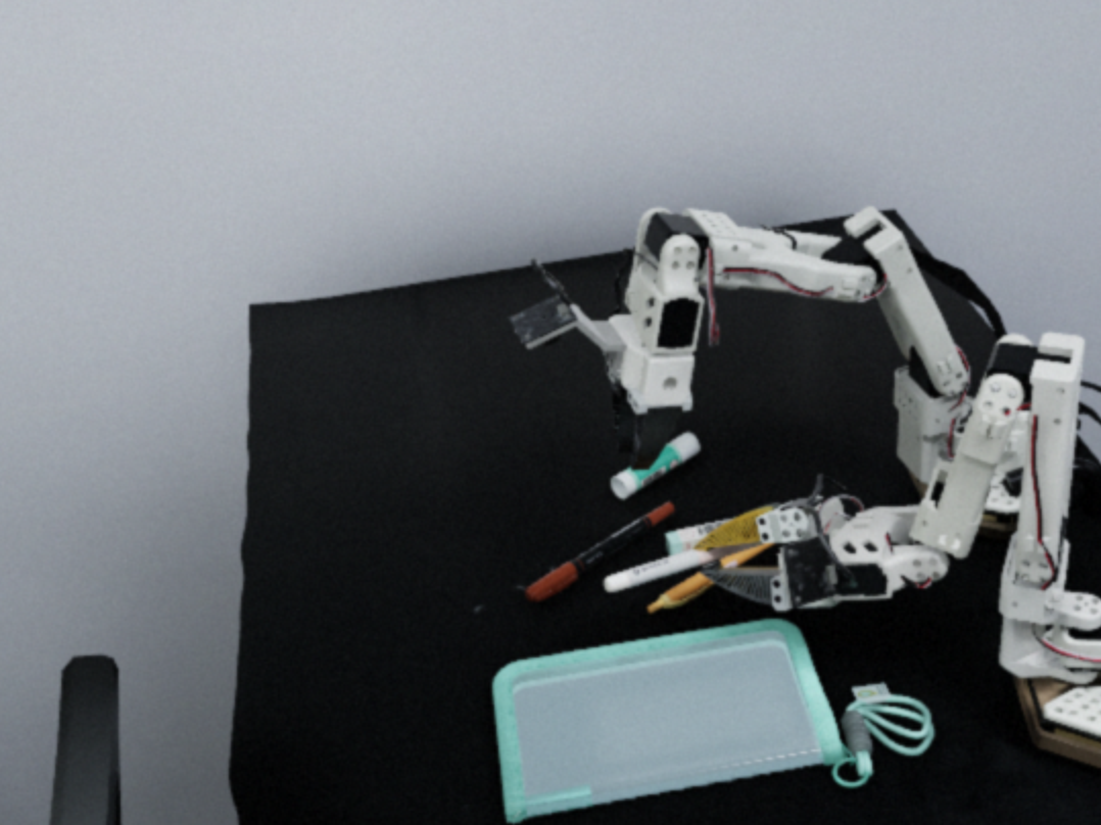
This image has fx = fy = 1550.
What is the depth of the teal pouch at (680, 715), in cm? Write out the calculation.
Real size ≈ 25.5 cm
Edges: (496, 735), (894, 694)
Size in pixels = √((894 − 496)² + (735 − 694)²) = 400 px
Distance from the camera = focal length × real size / size in pixels = 1550 × 25.5 / 400 = 98.8 cm
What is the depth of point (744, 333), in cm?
142.6
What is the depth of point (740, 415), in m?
1.31
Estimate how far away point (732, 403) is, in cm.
132.7
